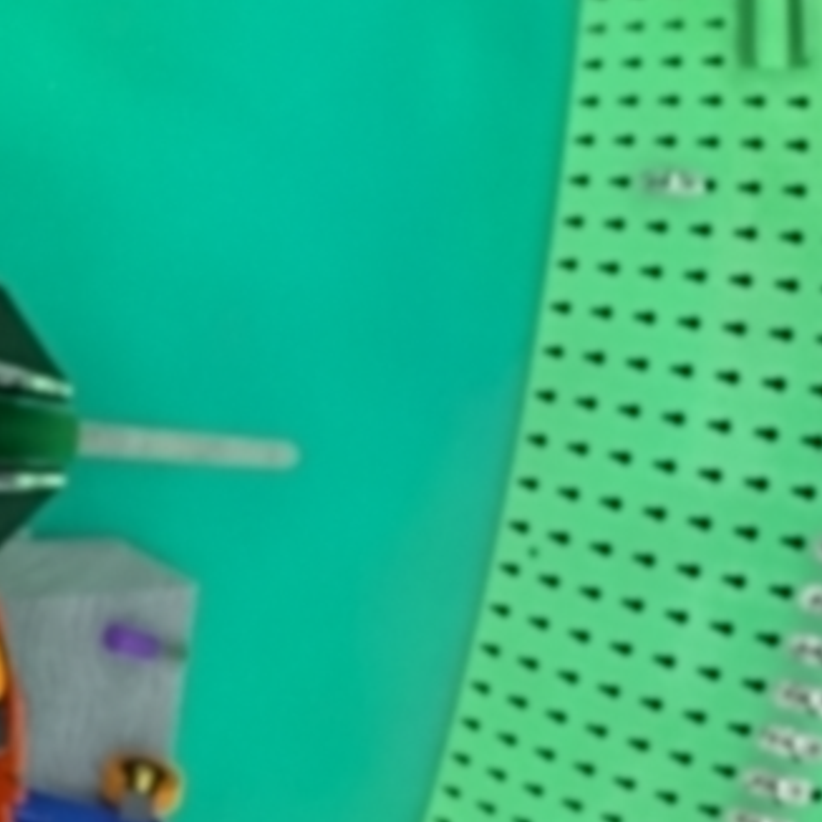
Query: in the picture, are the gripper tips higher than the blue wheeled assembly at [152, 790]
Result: Yes.
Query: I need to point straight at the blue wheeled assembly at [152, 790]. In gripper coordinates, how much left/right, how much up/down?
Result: 3.2 centimetres to the left, 16.8 centimetres down.
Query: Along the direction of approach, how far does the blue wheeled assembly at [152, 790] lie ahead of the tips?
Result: Roughly 17.0 centimetres.
